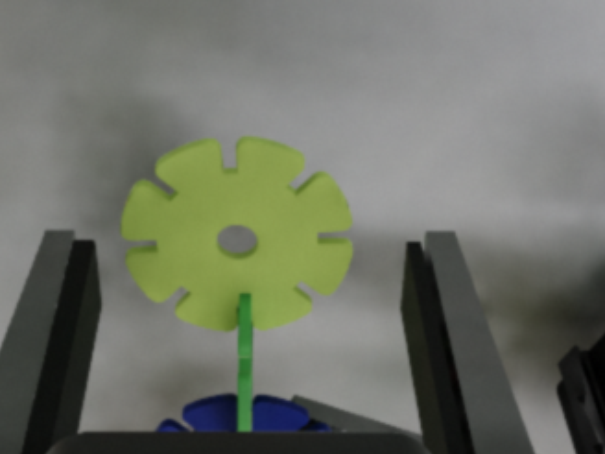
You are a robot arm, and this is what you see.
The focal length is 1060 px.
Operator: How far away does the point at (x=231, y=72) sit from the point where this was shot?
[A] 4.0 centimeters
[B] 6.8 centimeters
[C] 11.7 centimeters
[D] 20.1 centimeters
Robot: D
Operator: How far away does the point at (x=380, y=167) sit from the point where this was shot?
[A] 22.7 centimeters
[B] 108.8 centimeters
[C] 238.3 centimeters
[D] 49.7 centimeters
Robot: A
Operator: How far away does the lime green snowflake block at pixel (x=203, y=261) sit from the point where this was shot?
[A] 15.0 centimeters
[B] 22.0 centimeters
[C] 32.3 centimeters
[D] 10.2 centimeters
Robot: A
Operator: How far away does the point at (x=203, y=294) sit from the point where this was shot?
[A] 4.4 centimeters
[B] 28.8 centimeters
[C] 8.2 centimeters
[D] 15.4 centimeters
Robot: D
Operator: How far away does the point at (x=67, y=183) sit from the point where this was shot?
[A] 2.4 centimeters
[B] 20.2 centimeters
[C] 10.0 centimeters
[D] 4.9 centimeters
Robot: B
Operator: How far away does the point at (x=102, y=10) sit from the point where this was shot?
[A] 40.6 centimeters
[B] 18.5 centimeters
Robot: B
